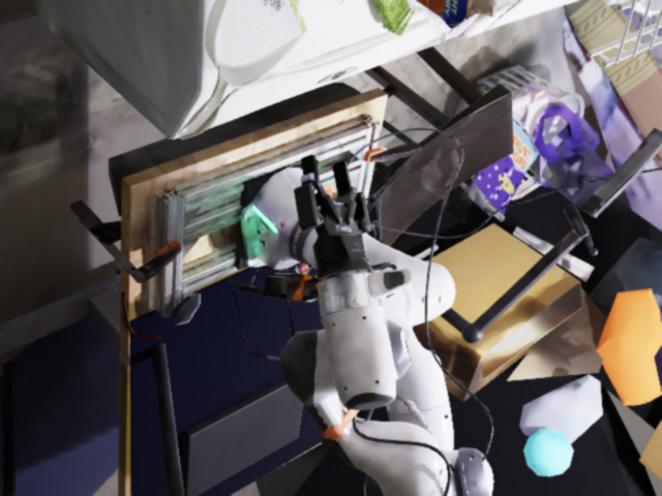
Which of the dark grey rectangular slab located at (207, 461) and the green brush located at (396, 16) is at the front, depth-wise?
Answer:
the green brush
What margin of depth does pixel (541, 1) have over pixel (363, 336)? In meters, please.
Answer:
0.77 metres
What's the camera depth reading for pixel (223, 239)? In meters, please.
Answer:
2.21 metres
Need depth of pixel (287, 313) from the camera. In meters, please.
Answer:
2.51 metres
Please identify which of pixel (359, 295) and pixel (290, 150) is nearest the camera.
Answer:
pixel (359, 295)
